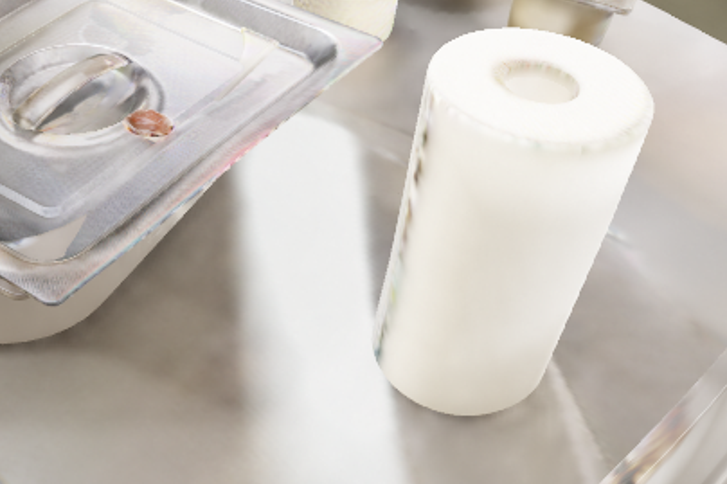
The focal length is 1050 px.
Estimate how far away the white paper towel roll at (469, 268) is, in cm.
60.8
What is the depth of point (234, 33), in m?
0.726
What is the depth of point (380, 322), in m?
0.663
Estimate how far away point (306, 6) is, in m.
0.882
